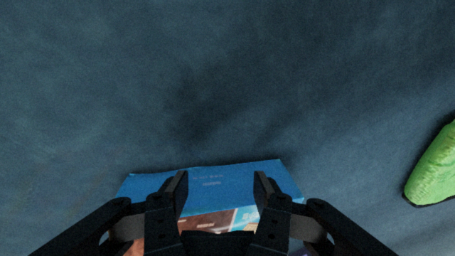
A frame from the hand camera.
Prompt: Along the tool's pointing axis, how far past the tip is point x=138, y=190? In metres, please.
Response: 0.017

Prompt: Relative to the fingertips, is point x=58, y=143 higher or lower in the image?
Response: higher

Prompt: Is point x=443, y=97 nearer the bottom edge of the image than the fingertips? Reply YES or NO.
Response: NO

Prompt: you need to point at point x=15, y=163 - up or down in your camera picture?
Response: up

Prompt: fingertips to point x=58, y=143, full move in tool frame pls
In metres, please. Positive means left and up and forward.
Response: (0.131, 0.030, 0.012)

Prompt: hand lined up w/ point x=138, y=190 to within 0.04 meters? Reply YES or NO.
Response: NO

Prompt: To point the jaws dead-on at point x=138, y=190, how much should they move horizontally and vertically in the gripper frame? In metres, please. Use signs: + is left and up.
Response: (0.071, -0.014)

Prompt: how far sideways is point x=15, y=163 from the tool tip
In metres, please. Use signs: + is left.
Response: 0.168

